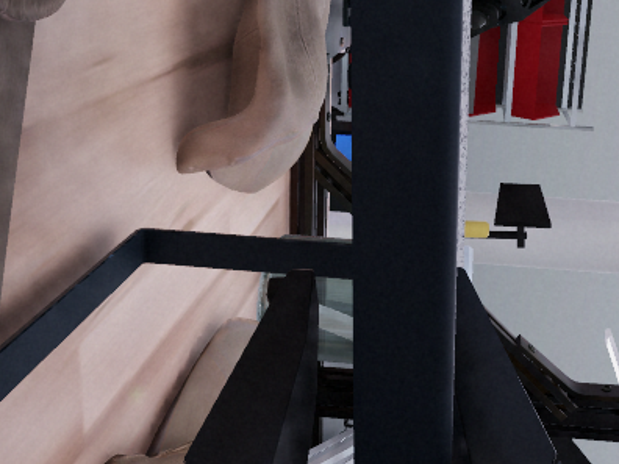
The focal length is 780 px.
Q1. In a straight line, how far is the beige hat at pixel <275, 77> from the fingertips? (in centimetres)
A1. Roughly 26.3cm.

